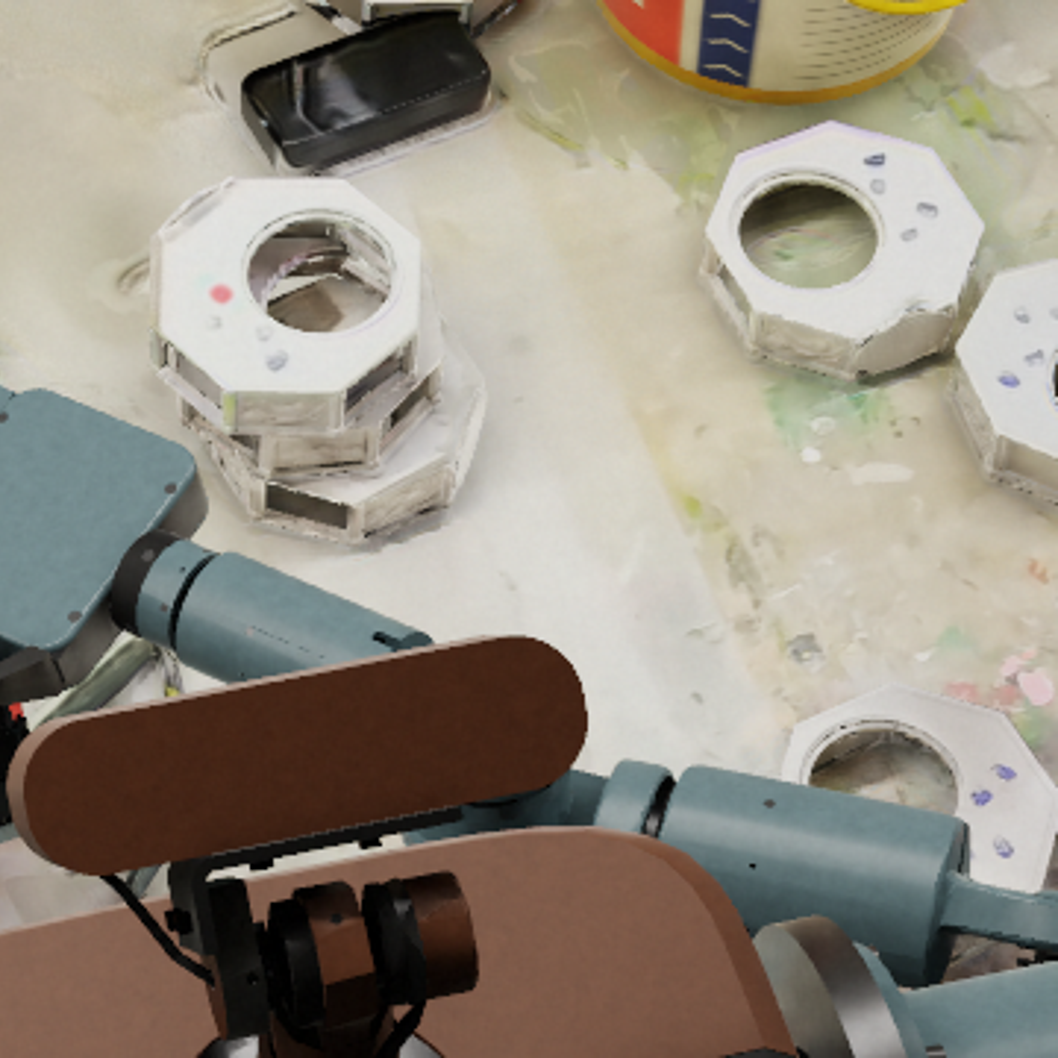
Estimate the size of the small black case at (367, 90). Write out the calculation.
Actual size ≈ 11.3 cm
Opposite edges: (252, 133), (478, 50)
Size in the image = sqrt((478 - 252)^2 + (133 - 50)^2) = 241 px
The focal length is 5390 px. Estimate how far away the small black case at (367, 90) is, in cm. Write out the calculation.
Distance = focal length * actual size / size in the image = 5390 * 11.3 / 241 = 252.7 cm
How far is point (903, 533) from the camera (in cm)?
238.4
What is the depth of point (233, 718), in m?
1.444
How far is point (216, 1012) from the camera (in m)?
1.468
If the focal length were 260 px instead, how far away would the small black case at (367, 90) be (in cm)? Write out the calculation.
Distance = focal length * actual size / size in the image = 260 * 11.3 / 241 = 12.2 cm
